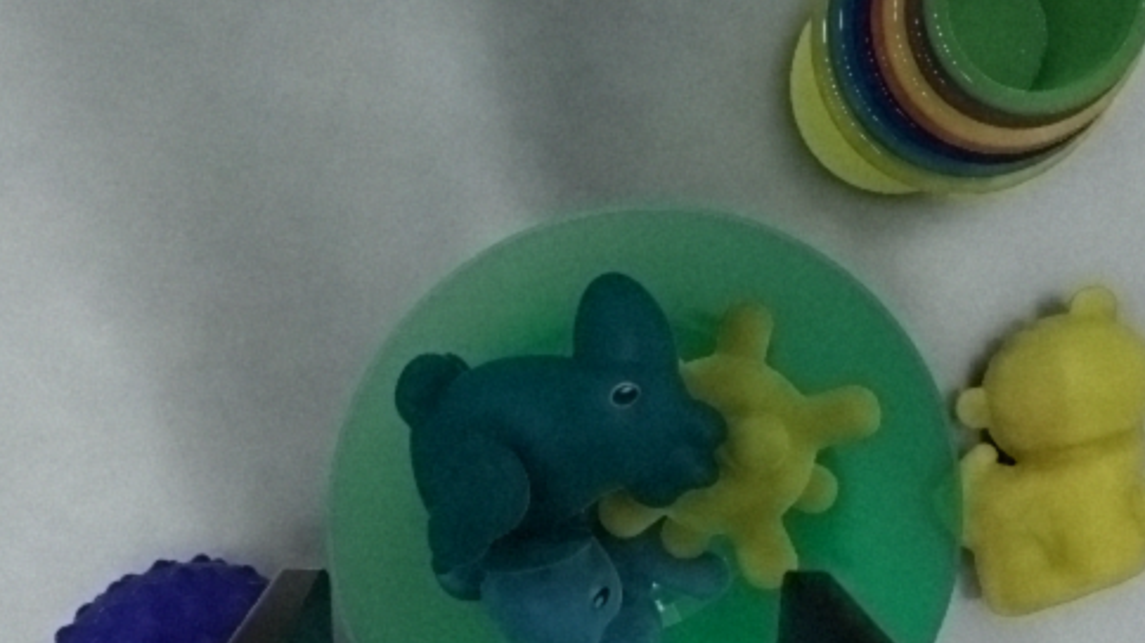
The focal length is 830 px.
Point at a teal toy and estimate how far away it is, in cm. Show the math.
Position in the image: (623, 421)
Edge pixels: (419, 490), (680, 375)
Apparent size = sqrt((680 - 419)**2 + (490 - 375)**2) = 285 px
True size ~ 6.8 cm
Depth = focal length * true size / apparent size = 830 * 6.8 / 285 = 19.8 cm
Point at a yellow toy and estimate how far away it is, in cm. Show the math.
Position in the image: (1063, 381)
Edge pixels: (1043, 319), (1081, 597)
Apparent size = sqrt((1081 - 1043)**2 + (597 - 319)**2) = 281 px
True size ~ 8.6 cm
Depth = focal length * true size / apparent size = 830 * 8.6 / 281 = 25.4 cm
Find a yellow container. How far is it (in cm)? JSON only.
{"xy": [859, 169], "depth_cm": 25.0}
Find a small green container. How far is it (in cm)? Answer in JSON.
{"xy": [1030, 20], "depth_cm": 22.3}
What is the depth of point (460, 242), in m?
0.27
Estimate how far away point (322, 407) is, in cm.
27.8
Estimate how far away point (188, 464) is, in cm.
28.0
